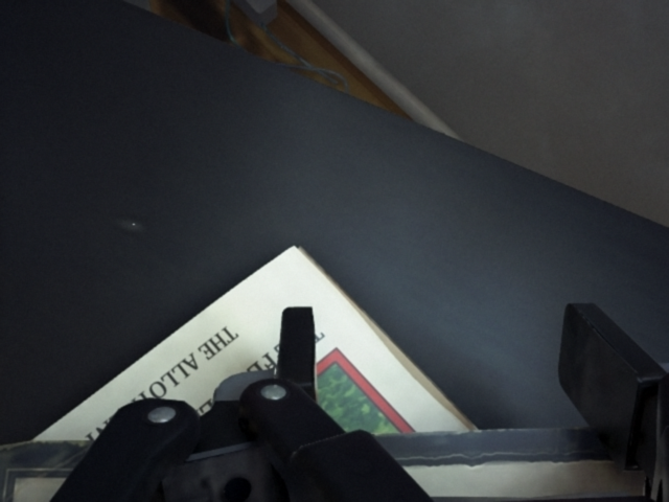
Operator: Would the hand remain short of the spot at pixel [363, 131] following a 200 mm forward move along its axis? (Y/N)
Robot: N
Operator: Would the hand remain short of the spot at pixel [61, 402] following a 30 mm forward move along its axis? (Y/N)
Robot: N
Operator: Would the hand remain short of the spot at pixel [66, 149] following a 110 mm forward move along its axis? (Y/N)
Robot: N
Operator: The spot at pixel [66, 149], left of the hand or right of it?
Robot: The side of the gripper that the spot at pixel [66, 149] is on is the left.
Operator: Find the gripper displacement, left-right and up-down in the camera view, that aligns it with the spot at pixel [363, 131].
Robot: Lining the jaws up with the spot at pixel [363, 131] requires a translation of 11 mm to the left and 38 mm up.
Operator: By how much, and which way, is the spot at pixel [61, 402] off to the side of the gripper?
Robot: Laterally, the spot at pixel [61, 402] lies away from the gripper tips by 99 mm to the left.
